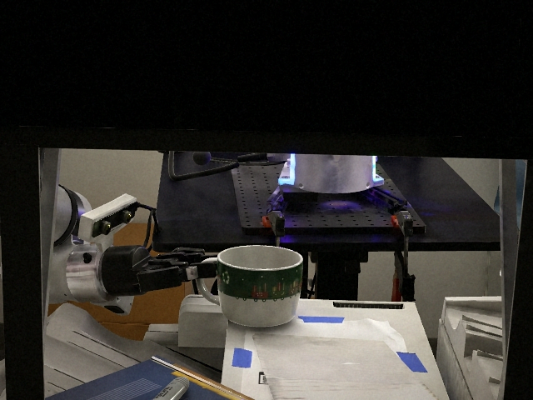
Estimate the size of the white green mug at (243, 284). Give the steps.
Real span ~ 15.5 cm
Opposite edges: (196, 281), (300, 288)
Span in pixels = sqrt((300 - 196)**2 + (288 - 281)**2) = 104 px
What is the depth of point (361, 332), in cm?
147.0
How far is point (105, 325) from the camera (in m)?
3.437
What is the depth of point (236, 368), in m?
1.342
